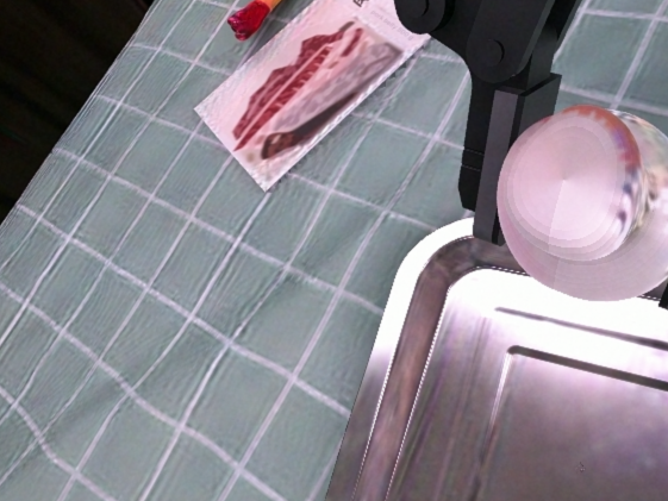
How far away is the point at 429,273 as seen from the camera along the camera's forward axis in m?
0.254

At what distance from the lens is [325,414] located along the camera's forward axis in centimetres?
26.4

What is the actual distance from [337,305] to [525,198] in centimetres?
20.0

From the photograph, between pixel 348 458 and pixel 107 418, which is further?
pixel 107 418

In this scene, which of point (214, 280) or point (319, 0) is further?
point (319, 0)

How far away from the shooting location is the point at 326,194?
12.02 inches

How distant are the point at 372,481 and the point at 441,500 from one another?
0.029 metres

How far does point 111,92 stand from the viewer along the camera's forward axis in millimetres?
416

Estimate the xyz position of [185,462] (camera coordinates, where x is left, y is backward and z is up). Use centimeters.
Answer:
(7.2, -28.3, -10.3)

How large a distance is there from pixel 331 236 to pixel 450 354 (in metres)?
0.087

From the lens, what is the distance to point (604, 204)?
2.98 inches

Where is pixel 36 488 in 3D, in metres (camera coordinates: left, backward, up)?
(0.150, -0.302, -0.121)

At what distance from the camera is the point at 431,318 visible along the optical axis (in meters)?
0.253

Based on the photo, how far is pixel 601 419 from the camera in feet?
0.702

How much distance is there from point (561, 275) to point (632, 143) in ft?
0.093

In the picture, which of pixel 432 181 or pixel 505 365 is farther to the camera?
pixel 432 181

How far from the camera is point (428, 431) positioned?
0.786 feet

